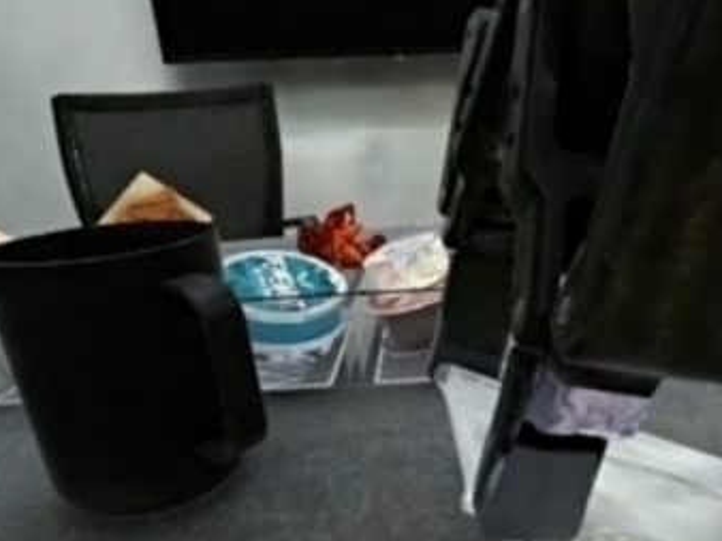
### Do you know how wide the black mug at pixel 114,338 is?
8.5 centimeters.

### I'd like the distance from the camera to the black mug at pixel 114,338.
20.7 centimeters.

### What's the biggest dimension of the black mug at pixel 114,338?
12.5 centimeters.

